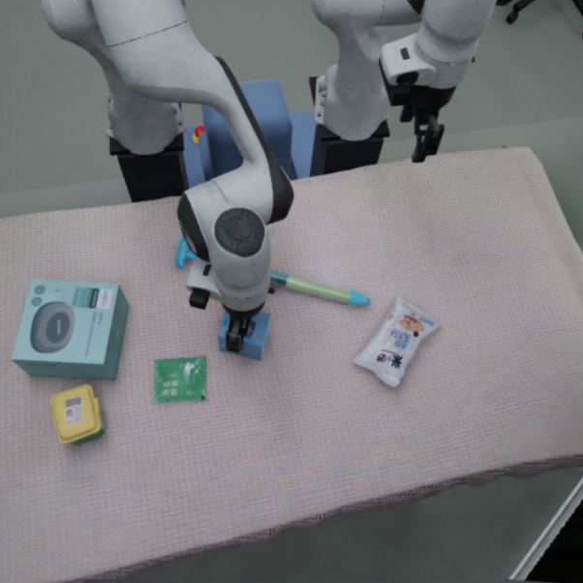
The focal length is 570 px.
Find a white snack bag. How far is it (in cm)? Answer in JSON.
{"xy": [409, 331], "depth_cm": 113.6}
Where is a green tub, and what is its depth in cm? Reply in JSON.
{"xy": [74, 420], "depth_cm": 98.2}
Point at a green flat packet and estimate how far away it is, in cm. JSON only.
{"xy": [177, 375], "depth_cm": 109.6}
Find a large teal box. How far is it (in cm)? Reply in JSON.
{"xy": [76, 312], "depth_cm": 104.5}
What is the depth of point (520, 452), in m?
1.077
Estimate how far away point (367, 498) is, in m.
1.028
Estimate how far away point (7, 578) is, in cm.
93.7
